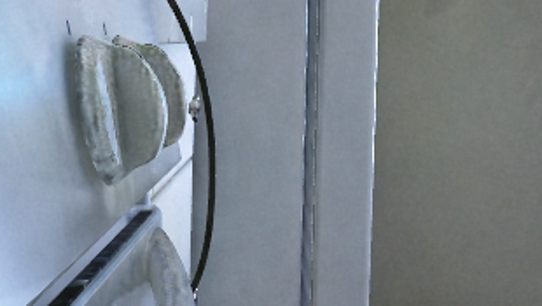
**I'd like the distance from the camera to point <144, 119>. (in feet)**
1.4

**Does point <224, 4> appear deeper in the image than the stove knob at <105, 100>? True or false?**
true

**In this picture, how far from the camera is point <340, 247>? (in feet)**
4.8

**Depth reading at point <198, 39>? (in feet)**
4.4

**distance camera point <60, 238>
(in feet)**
1.2

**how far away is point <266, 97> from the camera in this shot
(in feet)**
4.7

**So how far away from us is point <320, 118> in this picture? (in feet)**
4.7

